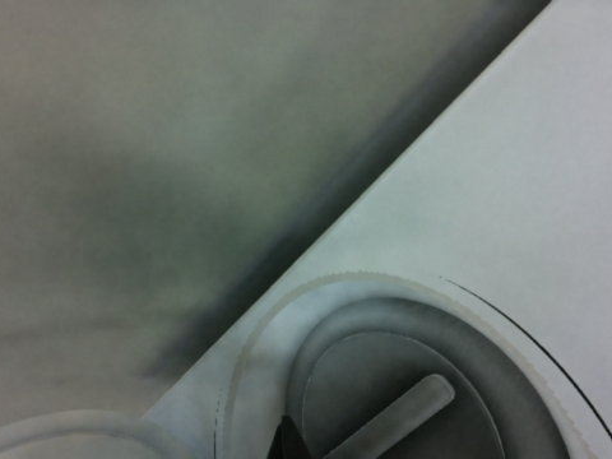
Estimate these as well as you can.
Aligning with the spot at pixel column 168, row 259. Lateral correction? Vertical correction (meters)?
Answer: Left: 0.048 m; up: 0.054 m.
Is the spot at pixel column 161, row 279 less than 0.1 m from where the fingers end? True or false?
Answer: True.
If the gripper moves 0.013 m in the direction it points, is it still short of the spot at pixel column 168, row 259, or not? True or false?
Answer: True.
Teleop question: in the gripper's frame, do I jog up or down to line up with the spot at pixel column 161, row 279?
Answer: Up.
